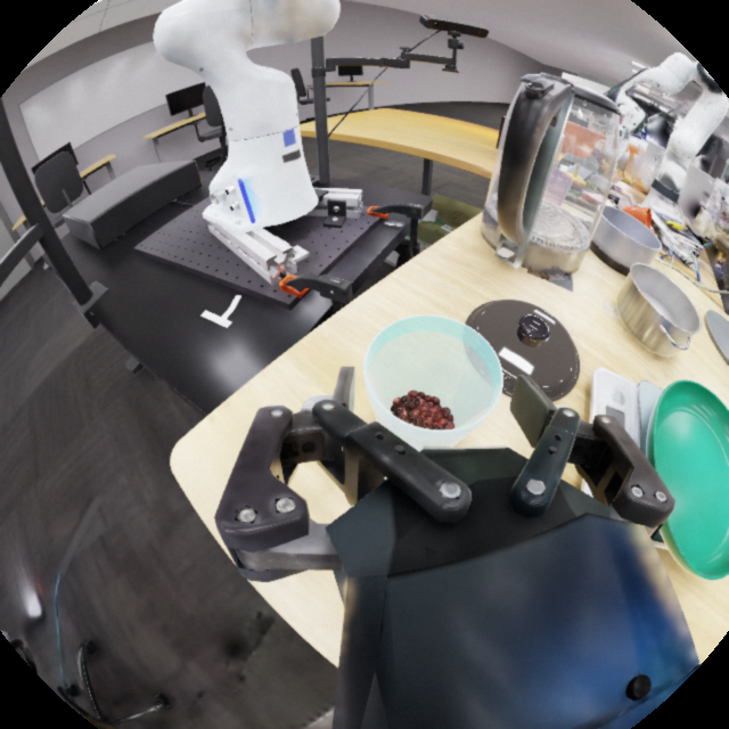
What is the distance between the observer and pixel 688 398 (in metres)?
0.18

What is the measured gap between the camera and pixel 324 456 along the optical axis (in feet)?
0.38

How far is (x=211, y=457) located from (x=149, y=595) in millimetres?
1073

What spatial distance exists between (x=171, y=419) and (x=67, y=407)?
81.1 centimetres

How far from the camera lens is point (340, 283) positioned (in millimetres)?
359

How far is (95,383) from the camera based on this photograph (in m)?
1.21

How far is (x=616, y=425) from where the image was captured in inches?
3.91

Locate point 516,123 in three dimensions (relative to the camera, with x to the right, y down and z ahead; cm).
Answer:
(12.8, -20.3, 18.4)

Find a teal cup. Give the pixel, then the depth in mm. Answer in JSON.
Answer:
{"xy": [465, 379], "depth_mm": 195}

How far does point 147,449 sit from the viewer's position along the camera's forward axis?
101.7 centimetres

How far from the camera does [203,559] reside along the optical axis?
2.589 feet

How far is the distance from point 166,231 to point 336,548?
0.71 metres

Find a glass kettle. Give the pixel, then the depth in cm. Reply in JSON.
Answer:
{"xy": [579, 156], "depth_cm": 20.9}

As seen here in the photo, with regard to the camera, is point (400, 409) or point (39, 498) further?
point (39, 498)

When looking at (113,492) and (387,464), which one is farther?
(113,492)

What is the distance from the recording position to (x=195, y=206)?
603 mm

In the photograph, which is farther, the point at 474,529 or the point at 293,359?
the point at 293,359

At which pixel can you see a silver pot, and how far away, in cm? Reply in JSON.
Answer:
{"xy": [665, 304], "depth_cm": 27.8}

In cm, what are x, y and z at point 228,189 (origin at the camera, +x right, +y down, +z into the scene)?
(-20.5, -26.3, 38.6)

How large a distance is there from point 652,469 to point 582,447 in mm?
35
